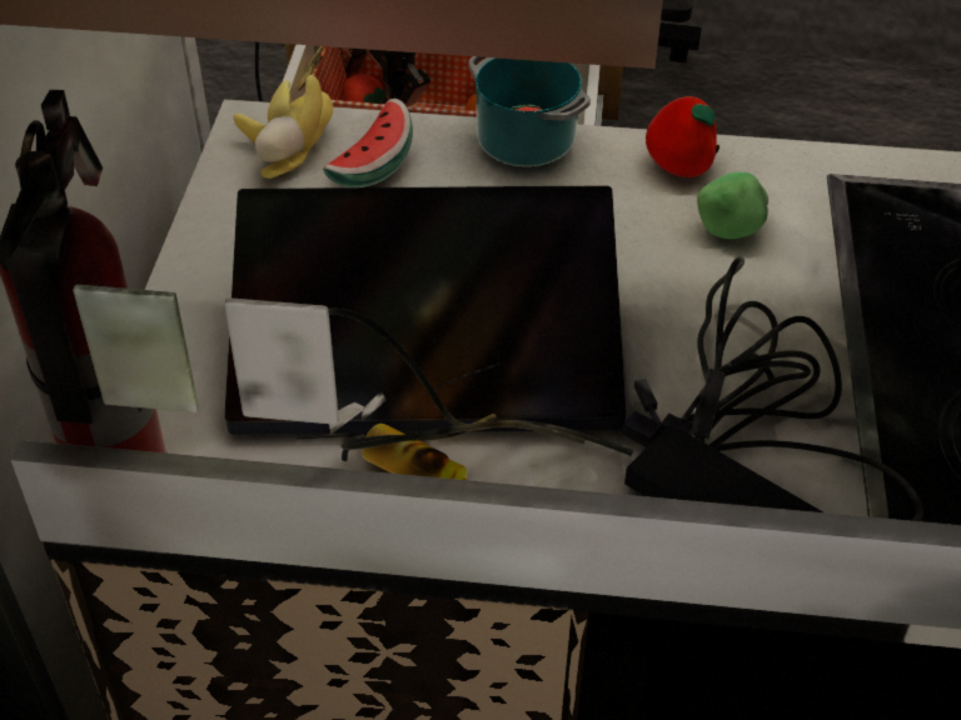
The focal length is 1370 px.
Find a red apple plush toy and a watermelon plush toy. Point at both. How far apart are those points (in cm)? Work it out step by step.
Red apple plush toy: at (688, 153), depth ~ 142.6 cm
Watermelon plush toy: at (374, 149), depth ~ 143.5 cm
Offset in the image plane ~ 32.8 cm
Depth offset = 143.5 - 142.6 = 0.9 cm
Distance = sqrt(offset in the image plane**2 + depth offset**2) = sqrt(32.8**2 + 0.9**2) = 32.8 cm
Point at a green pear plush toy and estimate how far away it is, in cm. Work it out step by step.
Pixel: (723, 208)
Edge pixels: (702, 222), (765, 190)
Span in pixels = sqrt((765 - 702)**2 + (222 - 190)**2) = 71 px
True span ~ 7.4 cm
Distance from the camera = focal length * true span / span in pixels = 1370 * 7.4 / 71 = 142.8 cm
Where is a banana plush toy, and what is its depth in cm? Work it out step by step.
Pixel: (292, 121)
Edge pixels: (271, 100), (307, 153)
Span in pixels = sqrt((307 - 271)**2 + (153 - 100)**2) = 64 px
True span ~ 6.7 cm
Distance from the camera = focal length * true span / span in pixels = 1370 * 6.7 / 64 = 143.4 cm
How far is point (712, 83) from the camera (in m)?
3.141
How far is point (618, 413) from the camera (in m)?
1.198
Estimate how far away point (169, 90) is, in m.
1.605
